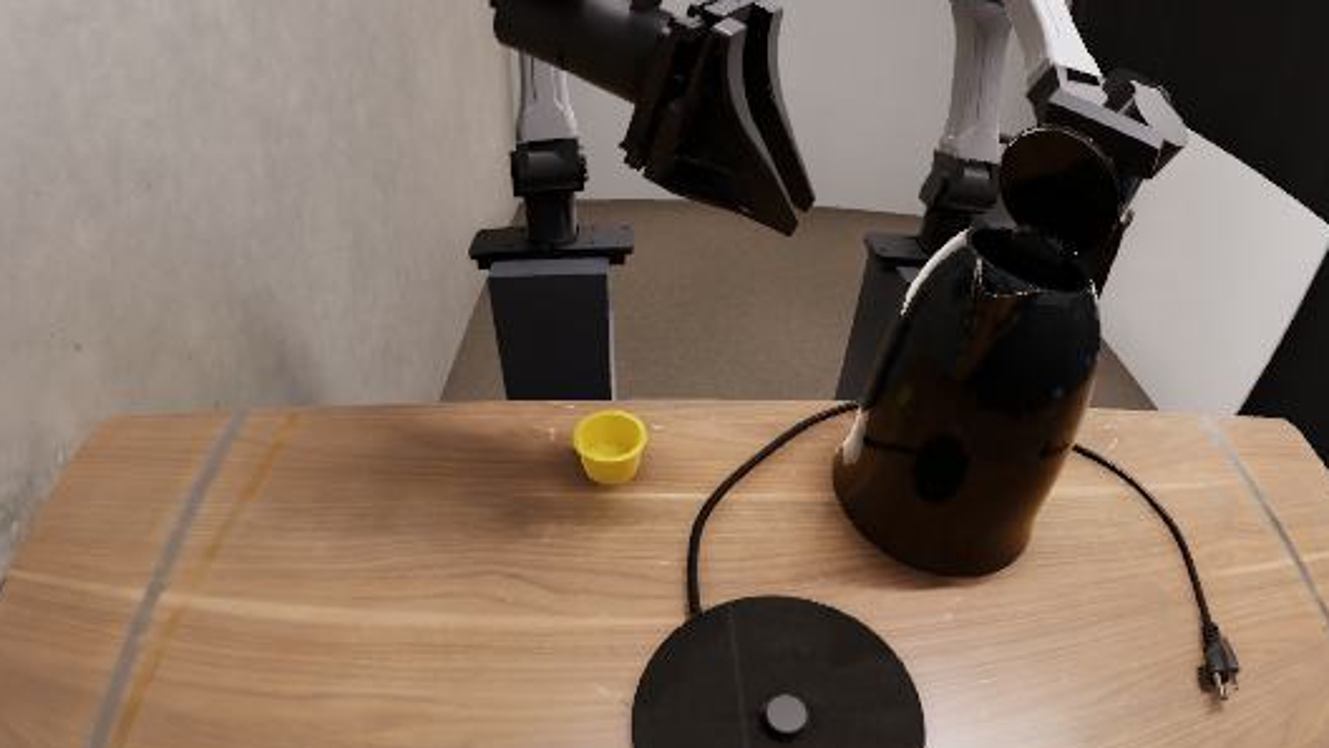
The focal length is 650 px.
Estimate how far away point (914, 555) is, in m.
0.429
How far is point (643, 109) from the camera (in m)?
0.296
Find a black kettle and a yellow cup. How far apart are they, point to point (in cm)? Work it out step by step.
Black kettle: pixel (970, 363), depth ≈ 34.0 cm
Yellow cup: pixel (607, 454), depth ≈ 50.2 cm
Difference across the image ≈ 22.5 cm
Depth difference = 50.2 - 34.0 = 16.2 cm
Straight-line distance = √(difference across the image² + depth difference²) = √(22.5² + 16.2²) = 27.7 cm
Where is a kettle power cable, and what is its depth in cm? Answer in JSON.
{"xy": [1222, 671], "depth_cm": 34.1}
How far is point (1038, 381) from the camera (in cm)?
32.8
